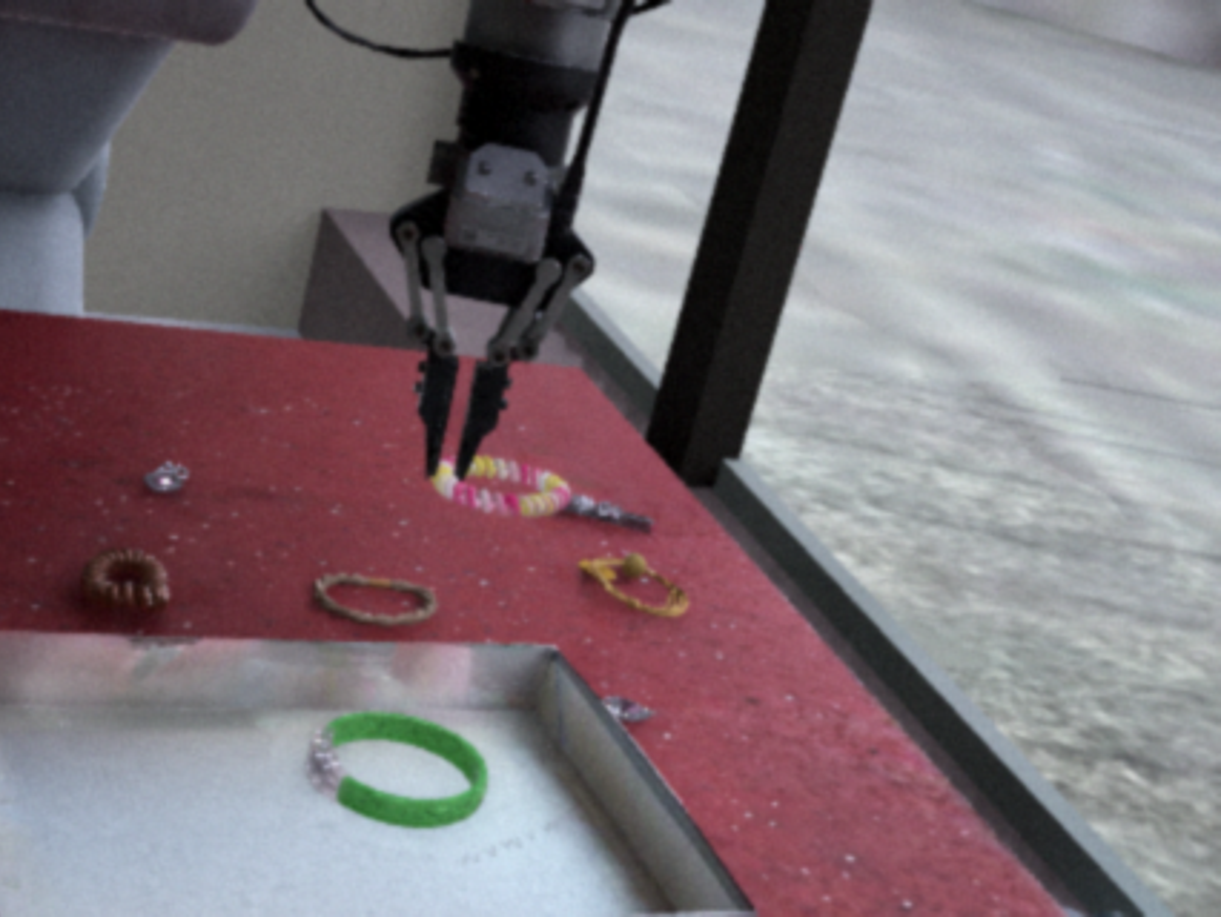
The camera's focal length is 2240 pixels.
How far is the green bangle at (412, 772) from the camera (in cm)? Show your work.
Actual span ≈ 7.6 cm
Endpoints: (310, 752), (487, 787)
Span in the image = √((487 - 310)² + (787 - 752)²) = 180 px
Depth = focal length × actual span / span in the image = 2240 × 7.6 / 180 = 94.6 cm
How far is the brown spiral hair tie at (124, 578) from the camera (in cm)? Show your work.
Actual span ≈ 4.0 cm
Endpoints: (80, 573), (165, 583)
Span in the image = √((165 - 80)² + (583 - 573)²) = 86 px
Depth = focal length × actual span / span in the image = 2240 × 4.0 / 86 = 104.2 cm
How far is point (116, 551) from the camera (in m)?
1.08
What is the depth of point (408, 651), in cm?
100.8
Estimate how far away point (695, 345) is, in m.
2.42
